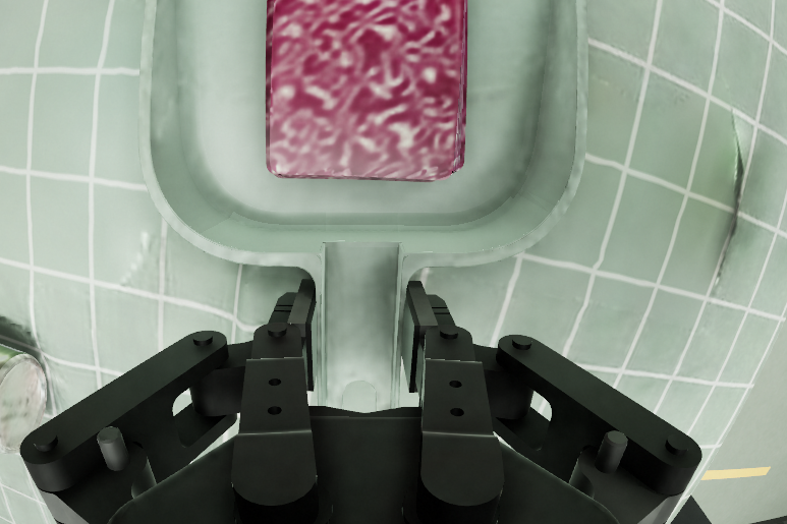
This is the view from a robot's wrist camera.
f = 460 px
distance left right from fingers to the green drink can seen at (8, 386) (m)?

0.174 meters left

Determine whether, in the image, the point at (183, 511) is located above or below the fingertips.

below

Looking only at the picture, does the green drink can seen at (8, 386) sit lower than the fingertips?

yes

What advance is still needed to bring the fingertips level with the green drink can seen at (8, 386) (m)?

about 0.005 meters

